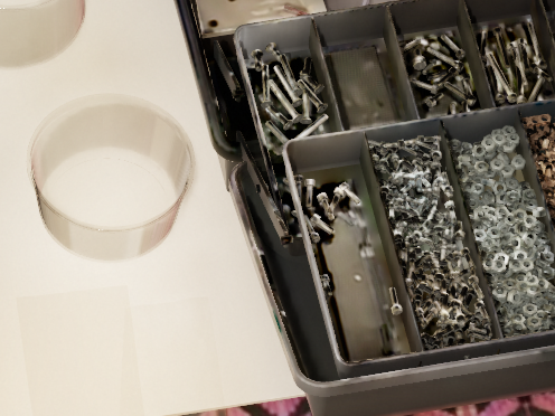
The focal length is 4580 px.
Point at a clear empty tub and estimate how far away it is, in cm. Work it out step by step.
Pixel: (120, 171)
Edges: (110, 93), (110, 262)
Span in pixels = 262 - 93 = 169 px
Actual span ≈ 9.8 cm
Depth = focal length · actual span / span in pixels = 4580 · 9.8 / 169 = 265.6 cm
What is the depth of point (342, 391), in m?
2.429
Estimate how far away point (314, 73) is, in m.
2.592
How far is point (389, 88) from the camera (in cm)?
258.9
